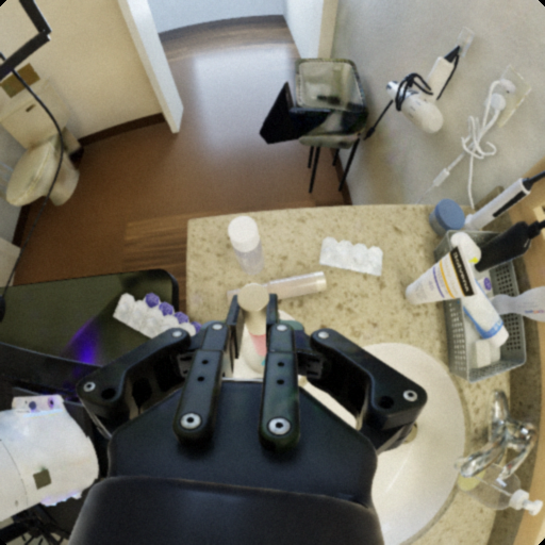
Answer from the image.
Q1. Which way is the beige cosmetic tube at <296, 285> from the gripper, left or right?
A1. right

Q2. Forward distance along the tool axis, fingertips to the beige cosmetic tube at <296, 285>? Measure in inches. Just the number.
A2. 6.9

Q3. The black cylinder at <514, 236> sideways from the fingers: how far? Measure in inches.
A3. right by 14.6

